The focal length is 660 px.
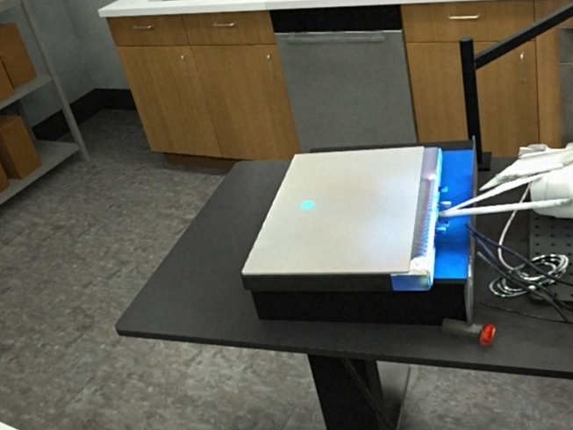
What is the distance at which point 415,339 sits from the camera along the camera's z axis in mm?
1051

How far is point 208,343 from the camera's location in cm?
116.3

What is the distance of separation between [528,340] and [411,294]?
0.600ft

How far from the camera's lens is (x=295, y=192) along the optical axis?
1239mm

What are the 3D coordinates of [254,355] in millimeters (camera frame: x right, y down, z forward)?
(-99, 445, 2186)

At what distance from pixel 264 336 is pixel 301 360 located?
1032mm

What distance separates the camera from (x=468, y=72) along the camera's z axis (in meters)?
1.295

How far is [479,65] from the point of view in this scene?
4.290ft

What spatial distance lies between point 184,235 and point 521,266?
0.702 m

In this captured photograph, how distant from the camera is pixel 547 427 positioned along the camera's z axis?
5.743ft

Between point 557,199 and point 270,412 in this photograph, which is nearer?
point 557,199

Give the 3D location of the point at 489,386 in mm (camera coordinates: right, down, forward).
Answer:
(568, 472, 1891)

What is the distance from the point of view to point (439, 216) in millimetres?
1137

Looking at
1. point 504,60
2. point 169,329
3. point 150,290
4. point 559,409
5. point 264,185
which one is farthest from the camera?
point 504,60

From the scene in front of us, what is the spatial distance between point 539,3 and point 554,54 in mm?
182

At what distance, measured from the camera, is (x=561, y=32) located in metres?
2.003

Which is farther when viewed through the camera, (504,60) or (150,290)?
(504,60)
